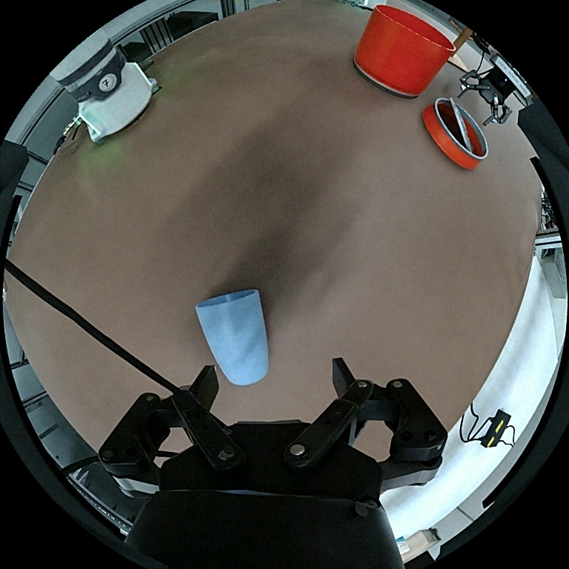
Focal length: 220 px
distance from camera to the blue cup located at column 248, row 345?
That's 23 cm.
need width of the blue cup located at column 248, row 345
Approximately 7 cm.
Estimate, in the real 3D scene, the distance from the blue cup located at column 248, row 345 to the orange container located at column 390, row 64.
Roughly 55 cm in a straight line.
